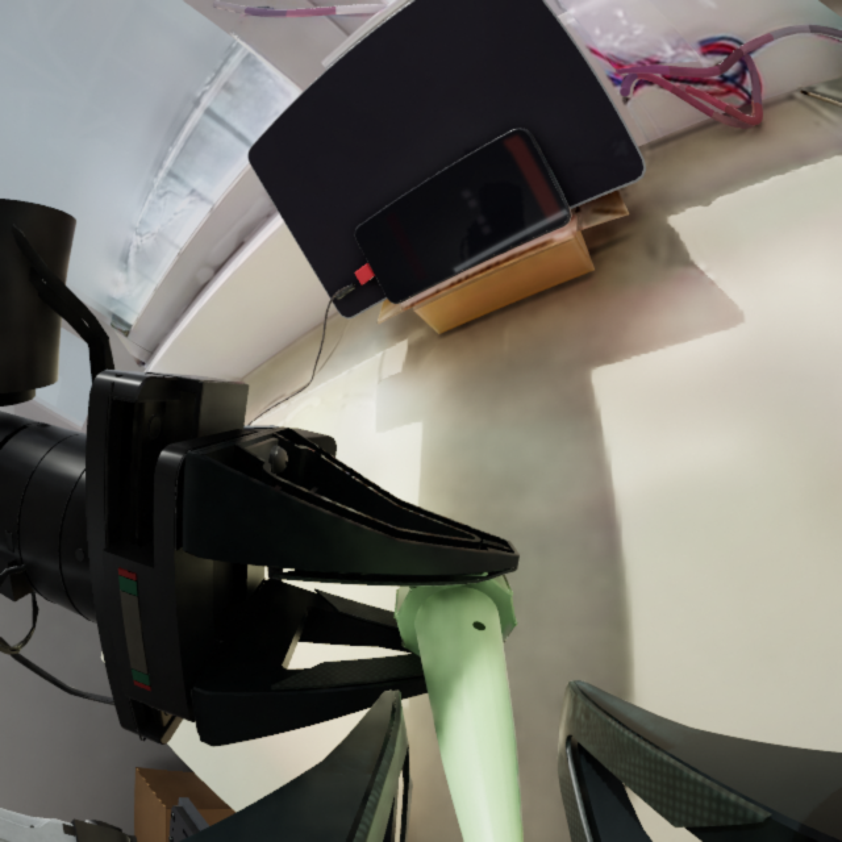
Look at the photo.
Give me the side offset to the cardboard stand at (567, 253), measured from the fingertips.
Right 9.1 centimeters
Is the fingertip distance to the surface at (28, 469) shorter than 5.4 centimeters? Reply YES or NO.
NO
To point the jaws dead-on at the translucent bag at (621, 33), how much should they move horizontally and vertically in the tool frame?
Right 12.7 centimeters, then up 32.3 centimeters
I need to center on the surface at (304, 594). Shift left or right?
Left
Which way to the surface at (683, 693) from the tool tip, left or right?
Right
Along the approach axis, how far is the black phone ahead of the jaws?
Roughly 20.5 centimeters
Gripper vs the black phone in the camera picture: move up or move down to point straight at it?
Up
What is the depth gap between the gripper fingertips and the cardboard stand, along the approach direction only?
Roughly 20.9 centimeters
